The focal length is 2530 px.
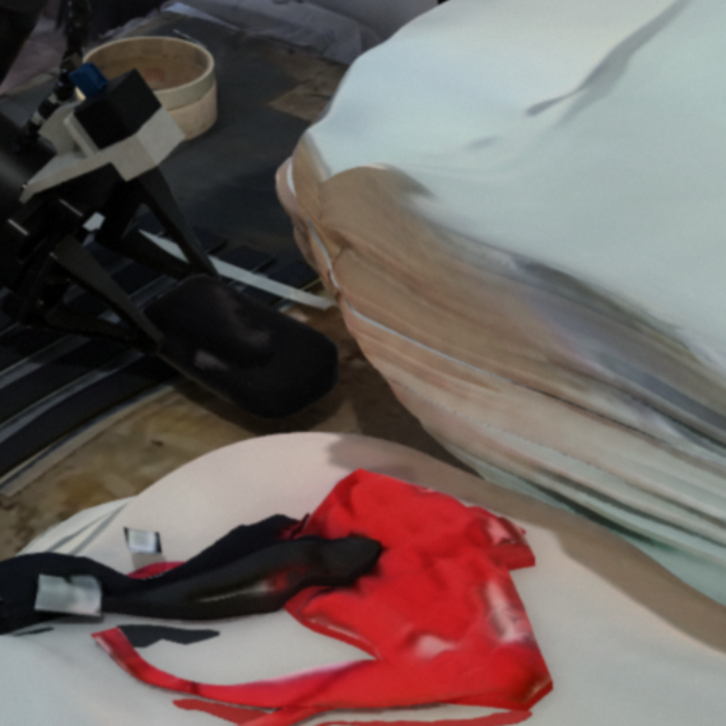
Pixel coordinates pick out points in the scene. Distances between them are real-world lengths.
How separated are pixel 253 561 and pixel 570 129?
0.964 feet

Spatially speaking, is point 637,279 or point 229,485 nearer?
point 637,279

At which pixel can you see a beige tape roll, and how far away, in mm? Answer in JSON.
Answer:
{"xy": [140, 42], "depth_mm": 1680}

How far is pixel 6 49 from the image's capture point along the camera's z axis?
4.342 feet

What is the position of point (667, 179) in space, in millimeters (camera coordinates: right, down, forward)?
(148, -89, 1232)

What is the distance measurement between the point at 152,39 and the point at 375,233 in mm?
539

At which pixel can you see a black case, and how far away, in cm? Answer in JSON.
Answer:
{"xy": [275, 369], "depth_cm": 130.7}

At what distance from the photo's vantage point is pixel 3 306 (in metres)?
1.36

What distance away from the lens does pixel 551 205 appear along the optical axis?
1.21 m

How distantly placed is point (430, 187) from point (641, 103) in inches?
6.30

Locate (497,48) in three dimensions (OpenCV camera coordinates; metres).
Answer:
(0.074, -0.172, 1.382)

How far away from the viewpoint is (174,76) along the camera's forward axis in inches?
66.56

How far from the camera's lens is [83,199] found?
134.1 centimetres

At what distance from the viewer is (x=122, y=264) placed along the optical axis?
1494mm

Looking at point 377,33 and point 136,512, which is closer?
point 136,512

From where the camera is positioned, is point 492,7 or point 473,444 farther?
point 492,7

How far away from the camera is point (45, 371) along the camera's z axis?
4.553 ft

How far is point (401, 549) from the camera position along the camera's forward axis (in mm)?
1130

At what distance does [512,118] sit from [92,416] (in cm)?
27.4
